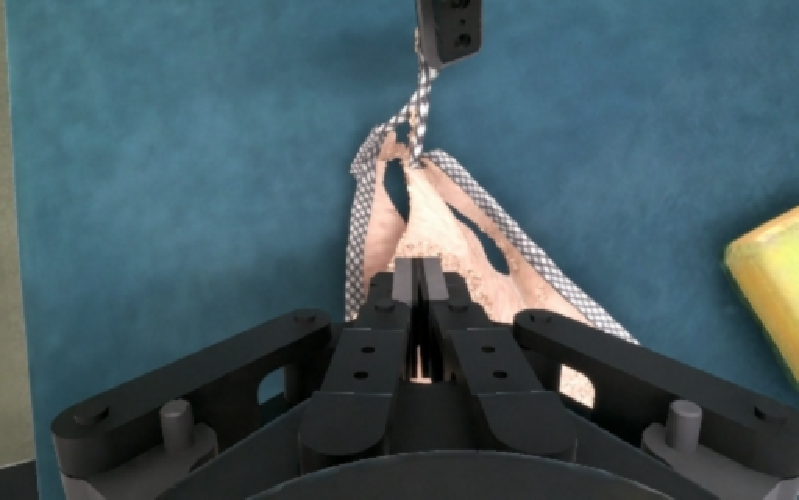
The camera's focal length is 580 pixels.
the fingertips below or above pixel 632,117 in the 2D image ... below
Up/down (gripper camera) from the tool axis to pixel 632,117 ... up
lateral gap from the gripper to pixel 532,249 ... 4.8 centimetres right
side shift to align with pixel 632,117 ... 9.8 centimetres right
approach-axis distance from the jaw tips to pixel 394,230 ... 7.2 centimetres
